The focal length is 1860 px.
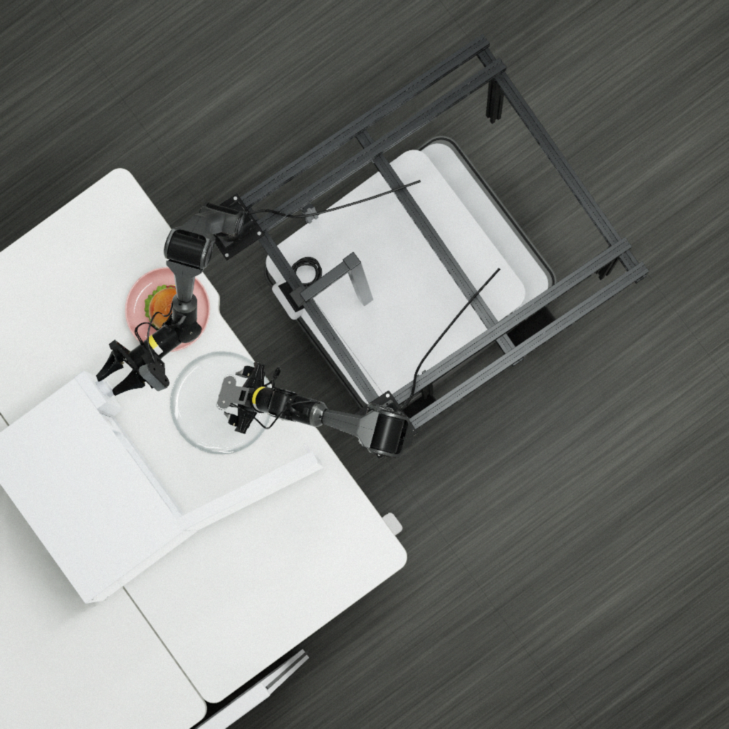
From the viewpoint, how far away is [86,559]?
166.38 inches

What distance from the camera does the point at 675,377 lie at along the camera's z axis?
5206 mm

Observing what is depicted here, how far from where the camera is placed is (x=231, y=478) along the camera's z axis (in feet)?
14.72

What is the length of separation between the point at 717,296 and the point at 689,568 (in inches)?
30.05

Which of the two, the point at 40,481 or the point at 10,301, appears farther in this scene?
the point at 10,301

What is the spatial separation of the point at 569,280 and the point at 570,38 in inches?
43.56

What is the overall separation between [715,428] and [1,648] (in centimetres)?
204.8

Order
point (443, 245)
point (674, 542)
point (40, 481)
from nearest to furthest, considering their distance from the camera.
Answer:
1. point (40, 481)
2. point (443, 245)
3. point (674, 542)

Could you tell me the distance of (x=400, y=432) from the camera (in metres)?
4.01

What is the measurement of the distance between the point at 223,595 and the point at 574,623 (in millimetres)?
1166

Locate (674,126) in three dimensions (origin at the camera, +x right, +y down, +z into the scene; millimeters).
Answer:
(877, -674, 5268)

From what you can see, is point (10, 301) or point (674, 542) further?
point (674, 542)

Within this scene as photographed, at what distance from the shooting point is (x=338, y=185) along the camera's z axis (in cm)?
529.7

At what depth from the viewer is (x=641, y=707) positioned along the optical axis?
513.2cm

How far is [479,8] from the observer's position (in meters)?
5.32

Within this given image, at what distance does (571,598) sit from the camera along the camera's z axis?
5.17 m

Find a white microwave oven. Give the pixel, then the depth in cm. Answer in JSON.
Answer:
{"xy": [43, 459], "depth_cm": 425.1}

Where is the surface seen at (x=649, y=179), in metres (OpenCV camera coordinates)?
(0.805, -0.522, 5.258)
